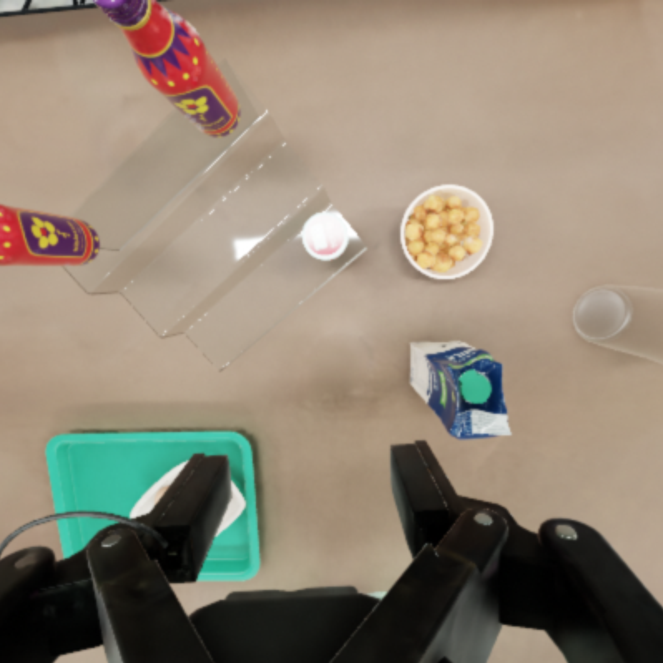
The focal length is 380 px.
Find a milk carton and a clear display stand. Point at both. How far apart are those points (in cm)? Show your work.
Milk carton: pixel (472, 411), depth ~ 39.6 cm
Clear display stand: pixel (195, 271), depth ~ 48.0 cm
Offset across the image ~ 35.7 cm
Depth offset = 48.0 - 39.6 = 8.4 cm
Distance = sqrt(offset across the image**2 + depth offset**2) = sqrt(35.7**2 + 8.4**2) = 36.7 cm
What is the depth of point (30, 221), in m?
0.327
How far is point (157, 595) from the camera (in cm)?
7.9
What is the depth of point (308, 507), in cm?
63.1
